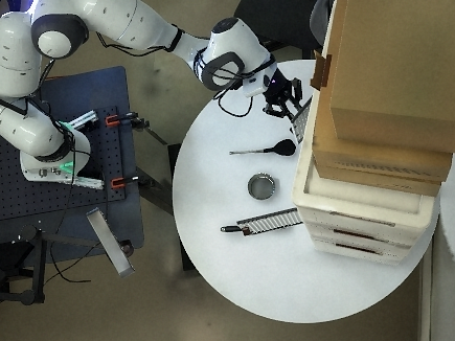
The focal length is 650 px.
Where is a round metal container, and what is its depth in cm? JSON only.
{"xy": [267, 187], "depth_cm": 222.2}
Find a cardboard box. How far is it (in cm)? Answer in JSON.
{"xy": [410, 184], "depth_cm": 125.9}
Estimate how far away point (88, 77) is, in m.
2.100
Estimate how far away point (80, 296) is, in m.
2.992
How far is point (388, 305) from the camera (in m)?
2.799
